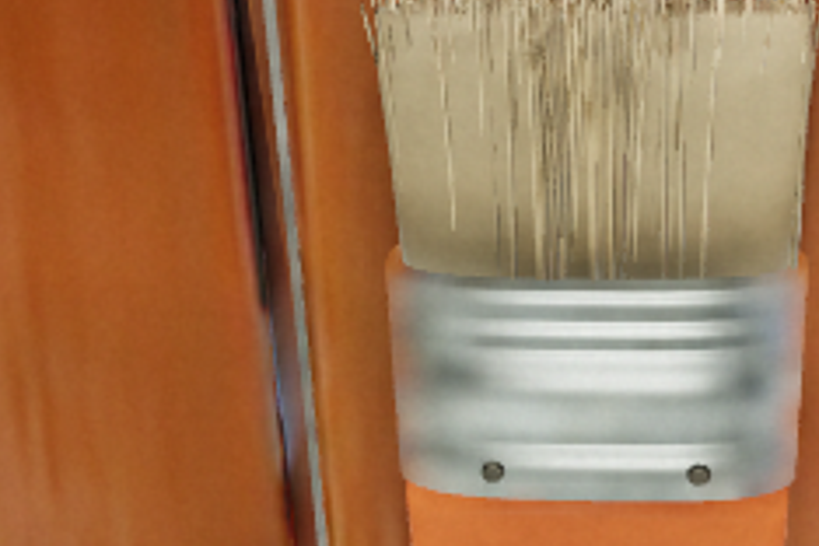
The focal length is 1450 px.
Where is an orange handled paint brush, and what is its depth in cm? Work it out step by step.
Location: (551, 376)
Edges: (388, 295), (805, 295)
Span in pixels = 805 − 388 = 417 px
Real span ≈ 3.5 cm
Depth = focal length × real span ÷ span in pixels = 1450 × 3.5 ÷ 417 = 12.2 cm
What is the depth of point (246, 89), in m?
0.127
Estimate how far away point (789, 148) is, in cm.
11.6
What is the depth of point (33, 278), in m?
0.135
